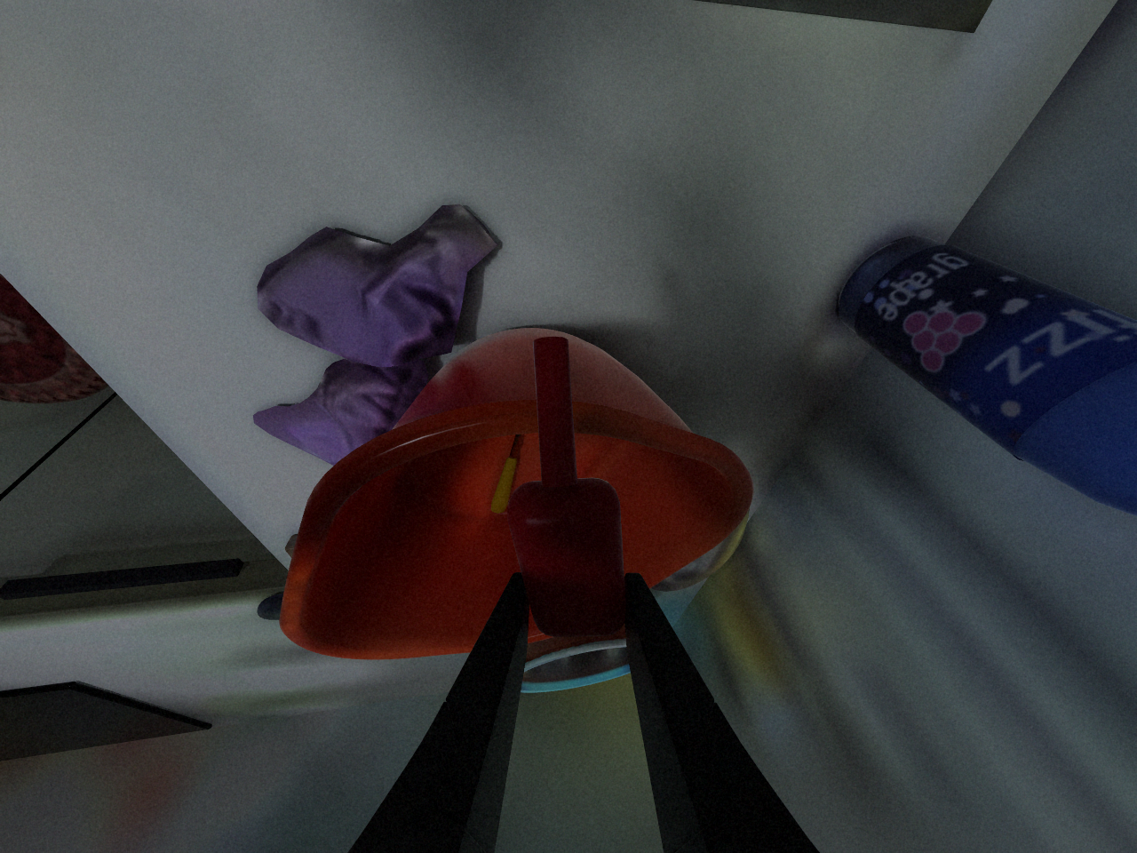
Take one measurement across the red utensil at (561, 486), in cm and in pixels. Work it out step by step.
Actual size ≈ 2.2 cm
Edges: (514, 489), (610, 484)
Size in pixels = √((610 - 514)² + (489 - 484)²) = 96 px
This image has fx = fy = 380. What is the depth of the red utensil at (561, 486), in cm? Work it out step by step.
Depth = focal length · actual size / size in pixels = 380 · 2.2 / 96 = 8.7 cm
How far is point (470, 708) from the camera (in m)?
0.073
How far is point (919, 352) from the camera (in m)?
0.210
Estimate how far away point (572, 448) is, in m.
0.082
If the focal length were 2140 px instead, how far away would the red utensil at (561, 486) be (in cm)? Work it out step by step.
Depth = focal length · actual size / size in pixels = 2140 · 2.2 / 96 = 49.0 cm
